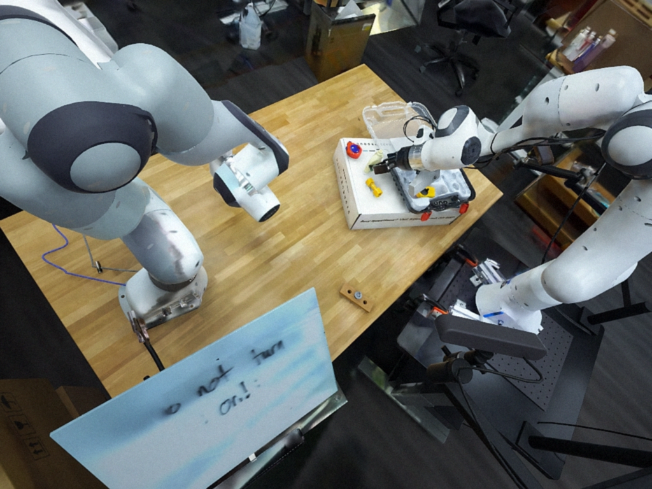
Q: How far into the scene is the large rectangular panel at x=223, y=401, counting from the camera?
A. 21.3 in
B. 10.5 in
A: A
Q: Estimate the distance between the camera and the wooden block at x=347, y=295.
A. 39.9 in
B. 25.0 in
C. 101.9 in
D. 63.8 in
A: A
Q: As seen in the photo, which lies farther from the camera: the spot at pixel x=478, y=395 or the spot at pixel x=101, y=468?
A. the spot at pixel x=101, y=468
B. the spot at pixel x=478, y=395
A: B
Q: Farther one, the spot at pixel x=286, y=125 or the spot at pixel x=648, y=190?
A. the spot at pixel x=286, y=125
B. the spot at pixel x=648, y=190
A: A
